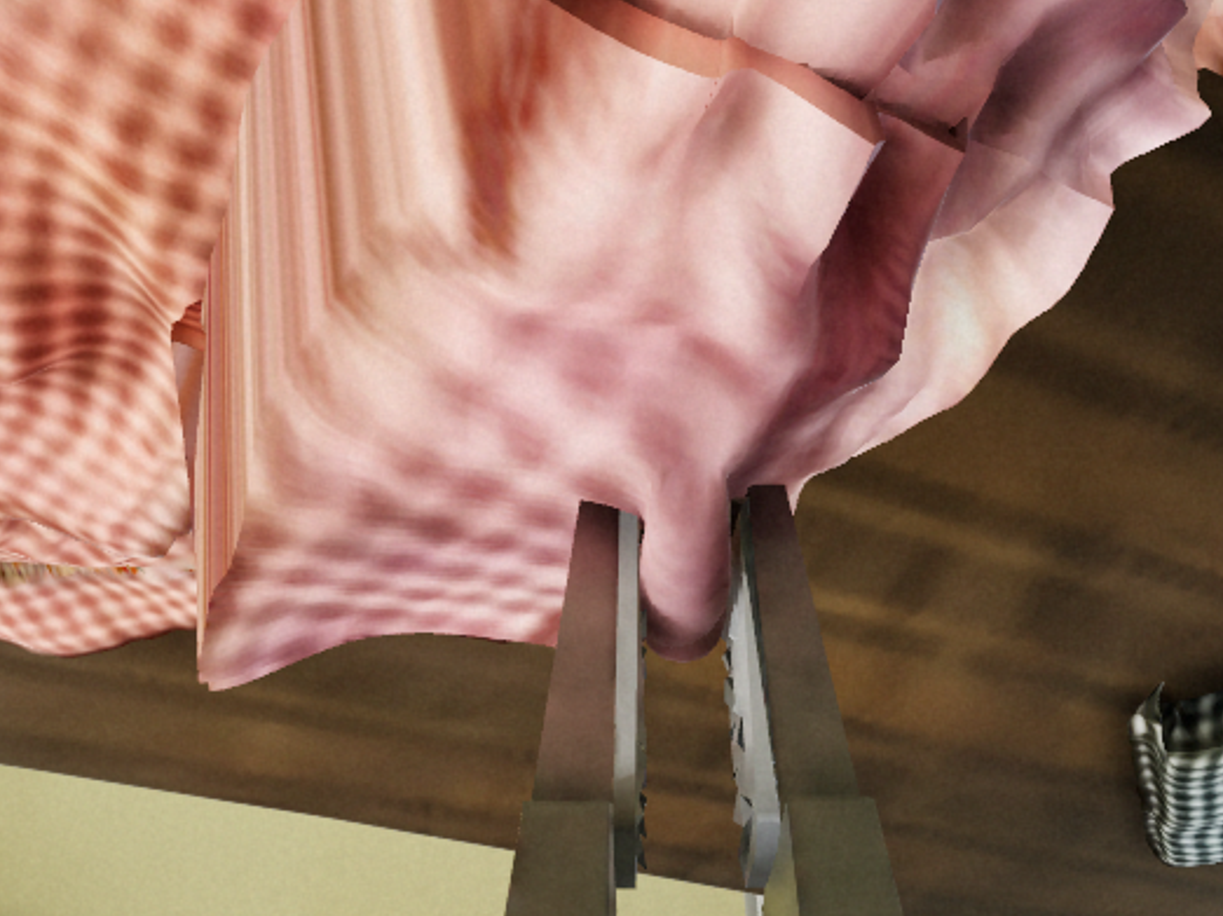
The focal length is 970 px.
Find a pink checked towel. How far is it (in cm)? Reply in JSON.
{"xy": [425, 338], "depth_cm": 9.9}
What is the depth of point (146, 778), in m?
0.413
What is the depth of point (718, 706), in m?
0.376
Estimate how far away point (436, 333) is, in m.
0.098
